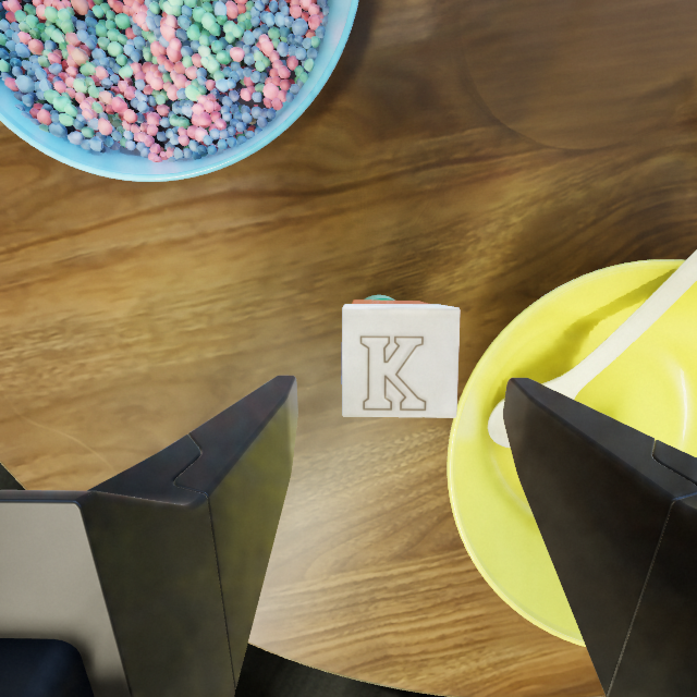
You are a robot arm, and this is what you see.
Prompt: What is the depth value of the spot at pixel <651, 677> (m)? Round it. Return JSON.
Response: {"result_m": 0.07}

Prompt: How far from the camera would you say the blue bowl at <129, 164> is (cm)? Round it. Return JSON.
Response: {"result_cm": 22}

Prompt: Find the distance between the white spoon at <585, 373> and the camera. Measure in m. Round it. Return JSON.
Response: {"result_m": 0.24}

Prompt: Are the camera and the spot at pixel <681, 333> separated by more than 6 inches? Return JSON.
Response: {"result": true}

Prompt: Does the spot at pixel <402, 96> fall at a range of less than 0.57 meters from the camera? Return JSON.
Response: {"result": true}

